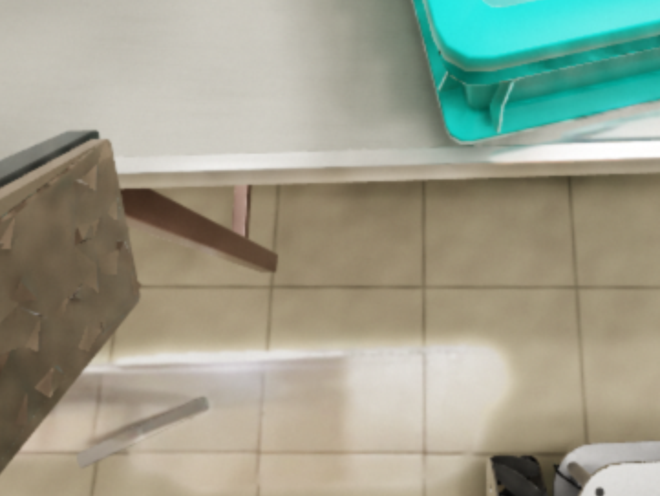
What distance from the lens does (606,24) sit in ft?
0.600

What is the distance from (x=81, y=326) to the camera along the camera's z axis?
76 millimetres

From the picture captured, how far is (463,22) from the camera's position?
19.2cm

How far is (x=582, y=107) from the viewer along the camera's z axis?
293mm

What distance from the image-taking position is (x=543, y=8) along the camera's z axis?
0.615 ft

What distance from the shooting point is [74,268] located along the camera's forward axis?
0.074m

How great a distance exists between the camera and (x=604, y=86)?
0.291 meters

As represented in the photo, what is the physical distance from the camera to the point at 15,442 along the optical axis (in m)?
0.067
